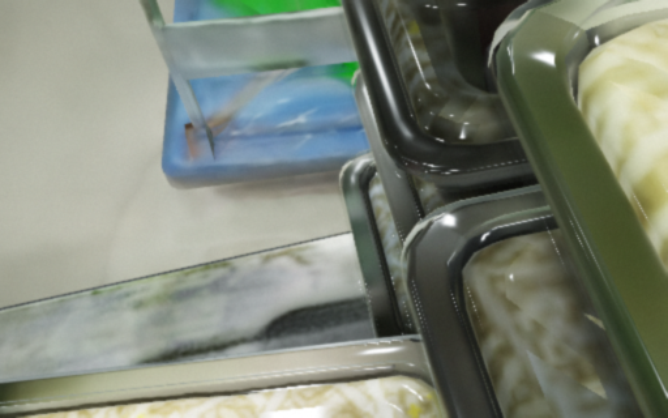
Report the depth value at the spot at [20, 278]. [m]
1.45 metres.

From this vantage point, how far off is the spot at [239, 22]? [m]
1.14 metres.

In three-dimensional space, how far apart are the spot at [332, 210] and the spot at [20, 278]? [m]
0.66 metres.

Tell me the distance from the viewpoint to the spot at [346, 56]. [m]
1.22 metres.

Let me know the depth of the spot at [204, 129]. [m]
1.35 metres.

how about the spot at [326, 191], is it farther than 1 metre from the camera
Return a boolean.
True

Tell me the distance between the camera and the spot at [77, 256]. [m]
1.47 metres.

